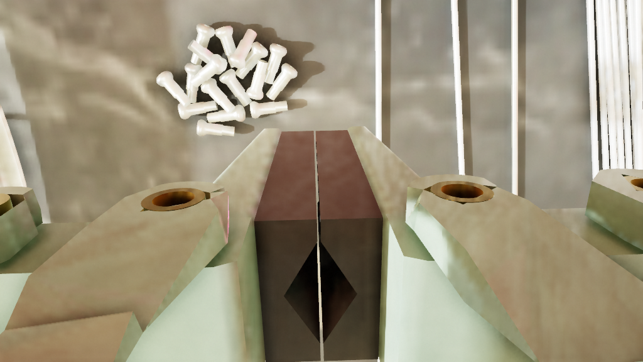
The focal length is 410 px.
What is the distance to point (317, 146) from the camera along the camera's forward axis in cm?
8.1

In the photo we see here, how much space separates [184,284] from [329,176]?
0.118ft

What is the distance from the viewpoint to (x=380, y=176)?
2.37 inches

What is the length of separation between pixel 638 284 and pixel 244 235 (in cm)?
3.2

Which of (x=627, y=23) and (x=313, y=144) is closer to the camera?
(x=313, y=144)

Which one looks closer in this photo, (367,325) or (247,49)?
(367,325)

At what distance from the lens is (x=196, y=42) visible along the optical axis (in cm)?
13.7

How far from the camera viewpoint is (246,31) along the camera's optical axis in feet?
0.462

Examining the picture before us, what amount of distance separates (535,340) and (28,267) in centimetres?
4.1

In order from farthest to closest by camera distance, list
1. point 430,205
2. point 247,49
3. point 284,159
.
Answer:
point 247,49 > point 284,159 > point 430,205

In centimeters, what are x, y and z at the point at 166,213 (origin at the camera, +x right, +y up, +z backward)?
(-1.4, -0.3, -3.6)

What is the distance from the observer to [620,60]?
14.6 centimetres

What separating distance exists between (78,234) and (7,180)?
0.154 meters

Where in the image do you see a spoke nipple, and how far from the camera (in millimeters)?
(237,113), 146 millimeters

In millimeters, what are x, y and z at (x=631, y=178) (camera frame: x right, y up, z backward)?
(33, 0, -43)

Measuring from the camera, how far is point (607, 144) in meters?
0.156

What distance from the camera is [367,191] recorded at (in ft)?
0.186

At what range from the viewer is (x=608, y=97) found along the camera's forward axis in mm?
148
